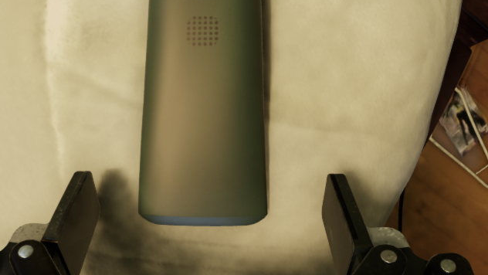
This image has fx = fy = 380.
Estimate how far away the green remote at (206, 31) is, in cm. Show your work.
True size ≈ 4.5 cm
Edges: (147, 31), (261, 31)
Size in pixels = 261 - 147 = 114 px
Depth = focal length × true size / size in pixels = 380 × 4.5 / 114 = 15.0 cm
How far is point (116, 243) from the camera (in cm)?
14.4
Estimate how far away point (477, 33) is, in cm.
31.5
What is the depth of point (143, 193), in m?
0.14
